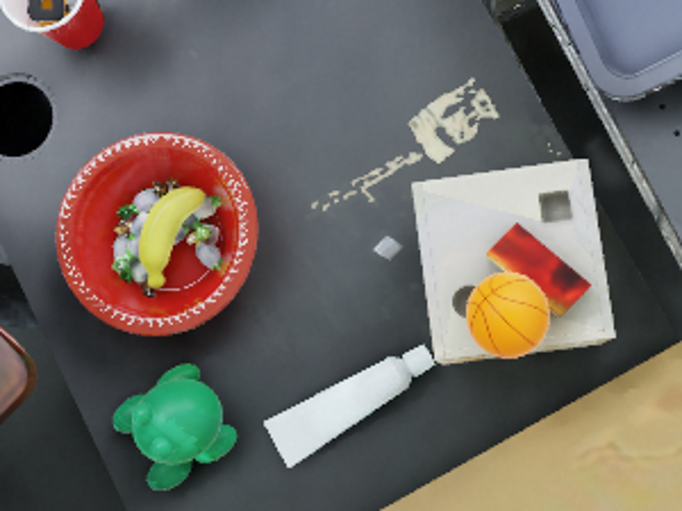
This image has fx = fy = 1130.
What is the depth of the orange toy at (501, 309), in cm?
81.1
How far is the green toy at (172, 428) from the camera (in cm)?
92.1
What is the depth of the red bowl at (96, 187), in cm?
99.2
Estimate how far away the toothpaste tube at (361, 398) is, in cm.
101.1
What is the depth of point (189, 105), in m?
1.047
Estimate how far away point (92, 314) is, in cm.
102.7
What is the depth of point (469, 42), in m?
1.031
